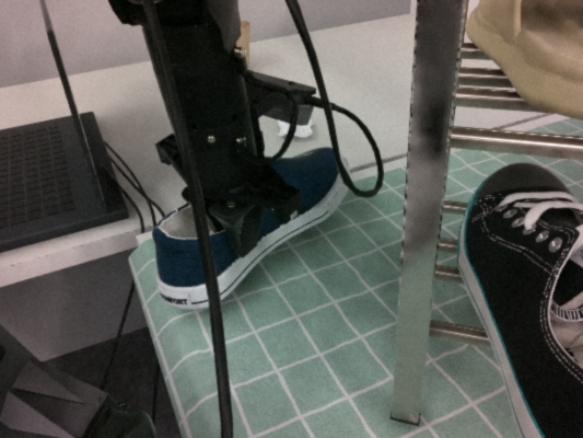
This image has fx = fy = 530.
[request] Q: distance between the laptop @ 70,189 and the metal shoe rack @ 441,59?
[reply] 570 mm.
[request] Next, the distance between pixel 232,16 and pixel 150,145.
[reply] 520 mm.
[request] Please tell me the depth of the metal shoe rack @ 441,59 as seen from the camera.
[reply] 225 mm.
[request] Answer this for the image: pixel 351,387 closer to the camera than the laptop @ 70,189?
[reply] Yes.
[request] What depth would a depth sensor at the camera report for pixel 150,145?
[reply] 810 mm.
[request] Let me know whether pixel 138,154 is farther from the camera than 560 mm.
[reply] Yes.
